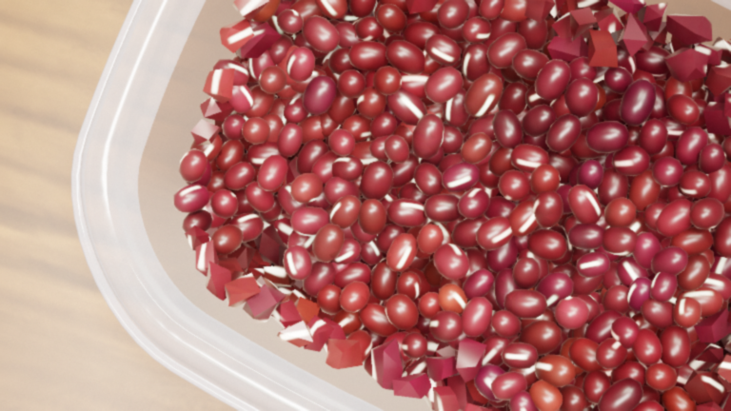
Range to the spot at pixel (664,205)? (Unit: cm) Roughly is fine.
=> 54 centimetres
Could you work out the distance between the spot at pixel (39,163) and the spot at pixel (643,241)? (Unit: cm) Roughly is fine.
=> 14 centimetres
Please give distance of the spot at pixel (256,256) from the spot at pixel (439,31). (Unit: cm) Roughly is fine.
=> 6 centimetres
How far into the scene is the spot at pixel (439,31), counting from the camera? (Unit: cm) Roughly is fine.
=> 56 centimetres
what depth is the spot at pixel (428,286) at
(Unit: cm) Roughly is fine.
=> 56 centimetres
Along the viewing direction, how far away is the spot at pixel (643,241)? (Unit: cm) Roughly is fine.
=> 54 centimetres
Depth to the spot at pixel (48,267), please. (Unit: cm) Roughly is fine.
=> 59 centimetres
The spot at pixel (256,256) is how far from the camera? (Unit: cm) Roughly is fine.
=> 57 centimetres
